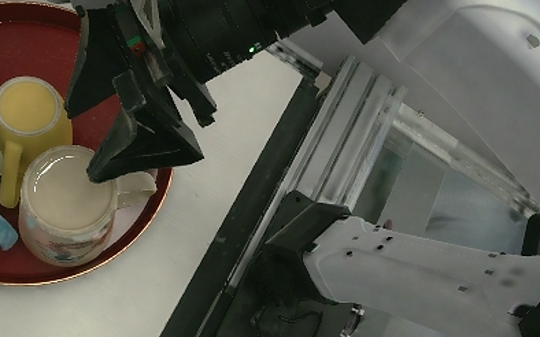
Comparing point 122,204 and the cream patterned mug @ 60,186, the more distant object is point 122,204.
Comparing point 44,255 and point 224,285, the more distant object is point 224,285.
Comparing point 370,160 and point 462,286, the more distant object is point 370,160.
